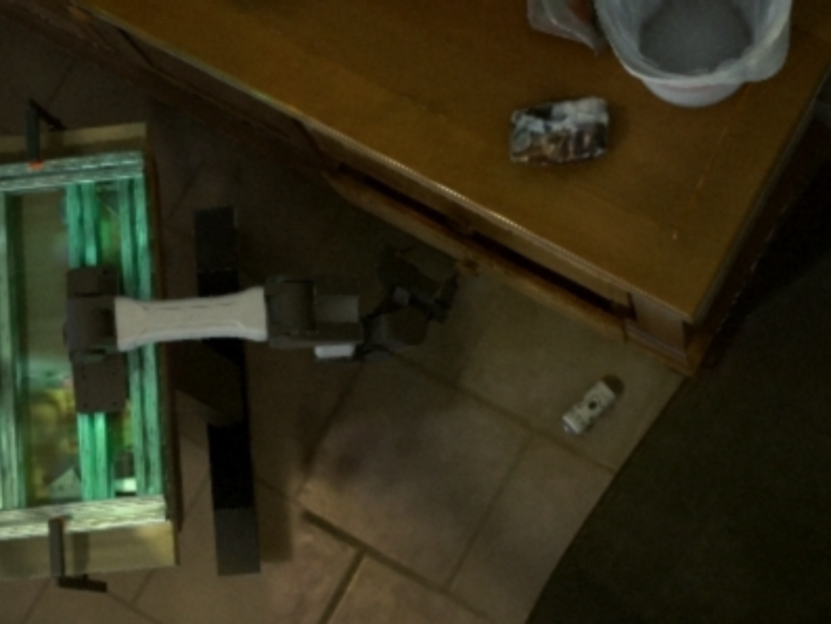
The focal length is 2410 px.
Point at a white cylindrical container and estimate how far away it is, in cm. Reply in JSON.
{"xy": [572, 421], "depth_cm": 391.4}
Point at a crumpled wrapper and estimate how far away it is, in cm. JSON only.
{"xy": [555, 135], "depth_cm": 309.3}
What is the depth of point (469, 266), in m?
3.75
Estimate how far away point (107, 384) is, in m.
3.23
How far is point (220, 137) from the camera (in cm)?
410.8
